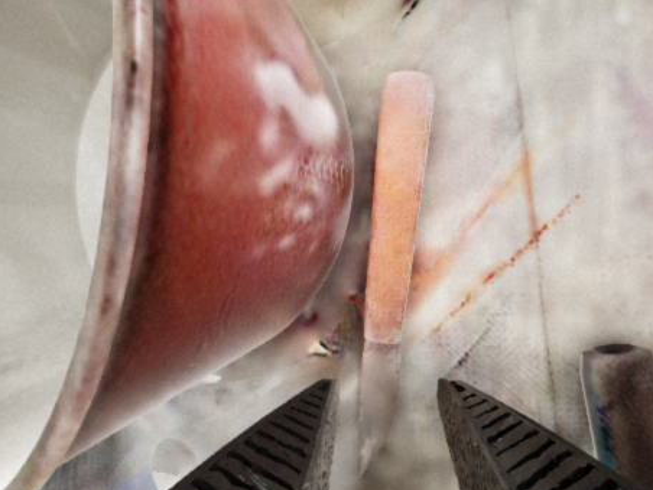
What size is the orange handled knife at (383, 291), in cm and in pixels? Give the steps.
Actual size ~ 17.5 cm
Opposite edges: (361, 475), (410, 71)
Size in the image = sqrt((410 - 361)**2 + (475 - 71)**2) = 407 px
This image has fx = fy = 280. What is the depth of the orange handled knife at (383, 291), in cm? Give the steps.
Distance from the camera = focal length * actual size / size in the image = 280 * 17.5 / 407 = 12.0 cm
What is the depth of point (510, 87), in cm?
10.5
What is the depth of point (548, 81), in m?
0.101
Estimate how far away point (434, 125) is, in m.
0.115
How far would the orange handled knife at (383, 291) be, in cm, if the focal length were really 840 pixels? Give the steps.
Distance from the camera = focal length * actual size / size in the image = 840 * 17.5 / 407 = 36.1 cm
